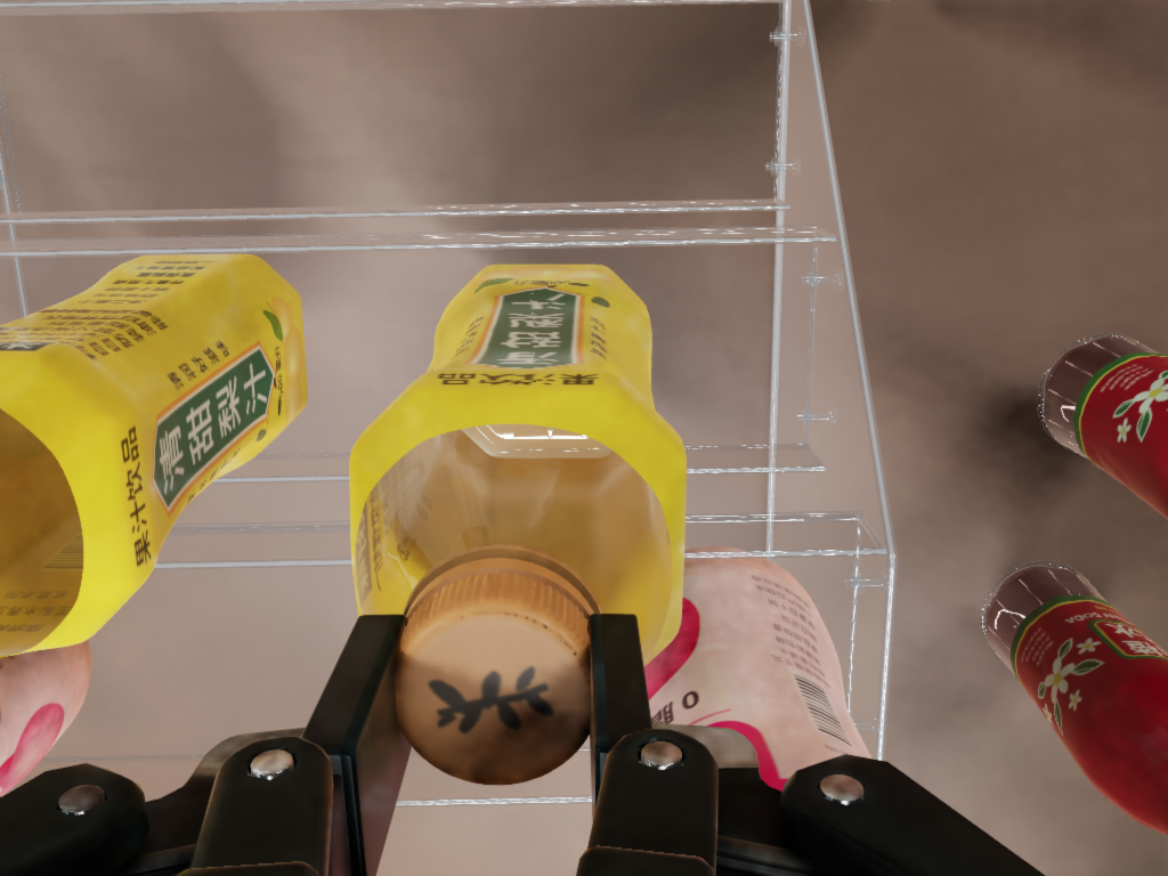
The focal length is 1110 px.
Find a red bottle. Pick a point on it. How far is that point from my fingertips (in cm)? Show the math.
Where the fingertips would meet: pixel (500, 678), depth ≈ 16.4 cm
Red bottle: pixel (1094, 675), depth ≈ 39.4 cm
Forward = object depth - fingertip depth = 39.4 - 16.4 = 23.0 cm
Right of the fingertips ≈ 19.4 cm
Down from the fingertips ≈ 4.9 cm
Straight-line distance = √(forward² + right² + down²) = √(23.0² + 19.4² + 4.9²) = 30.5 cm
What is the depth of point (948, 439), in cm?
46.5
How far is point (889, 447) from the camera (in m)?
0.465
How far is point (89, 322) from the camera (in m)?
0.262
